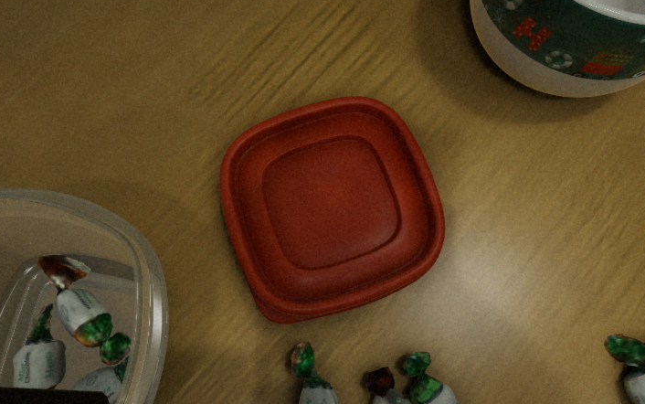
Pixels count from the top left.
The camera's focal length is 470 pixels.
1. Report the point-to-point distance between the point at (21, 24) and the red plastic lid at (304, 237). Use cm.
~22.3 cm.
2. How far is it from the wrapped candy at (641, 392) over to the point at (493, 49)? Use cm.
~18.4 cm.
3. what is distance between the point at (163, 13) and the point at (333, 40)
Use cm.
~10.7 cm.
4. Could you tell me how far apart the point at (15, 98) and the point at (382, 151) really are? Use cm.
~21.8 cm.
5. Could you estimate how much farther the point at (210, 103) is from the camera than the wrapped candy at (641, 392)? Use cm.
~5.8 cm.
